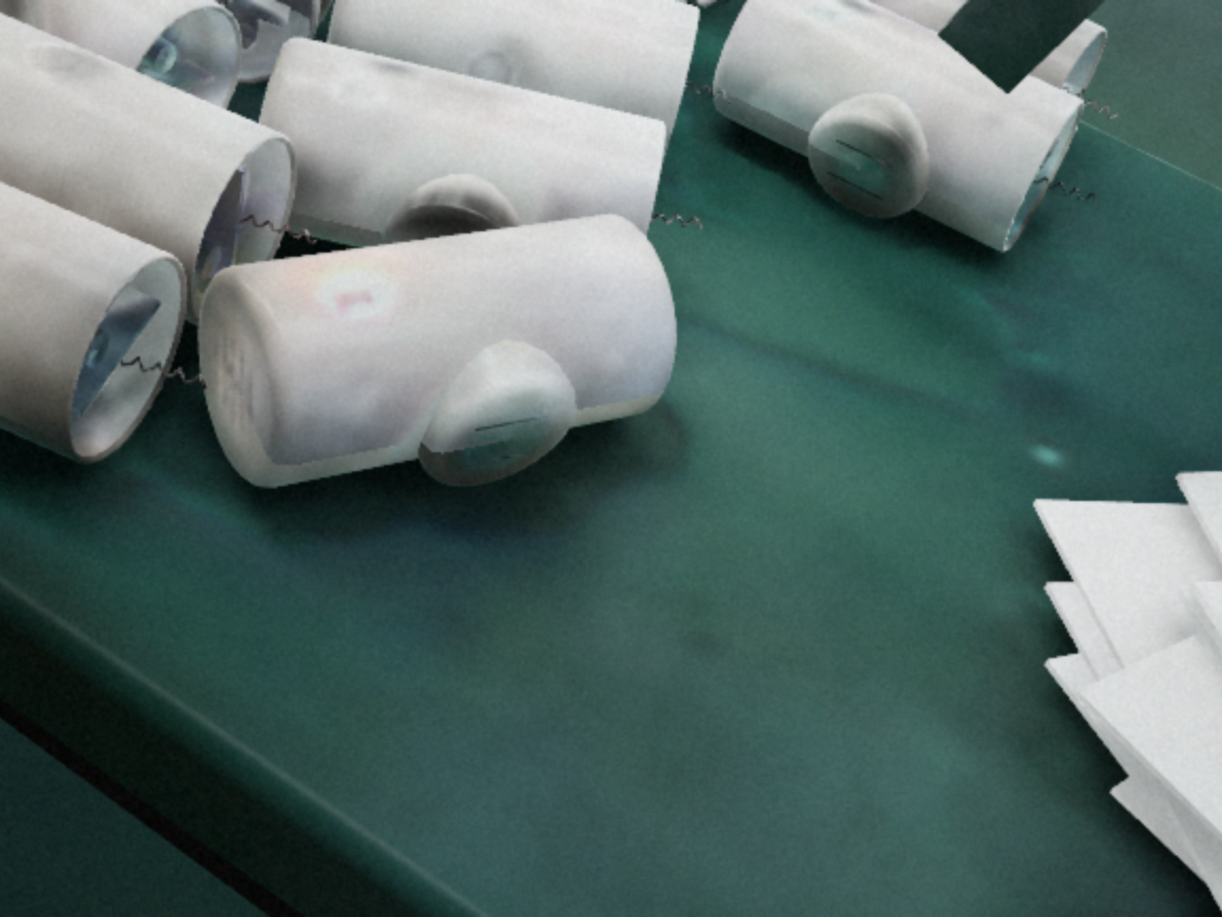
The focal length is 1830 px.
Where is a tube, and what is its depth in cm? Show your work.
Pixel: (561, 310)
Edges: (206, 395), (676, 331)
Apparent span = √((676 - 206)² + (395 - 331)²) = 474 px
Actual span ≈ 9.9 cm
Depth = focal length · actual span / apparent span = 1830 · 9.9 / 474 = 38.2 cm
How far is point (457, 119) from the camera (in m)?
0.418
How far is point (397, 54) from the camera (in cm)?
46.9
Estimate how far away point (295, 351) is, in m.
0.350
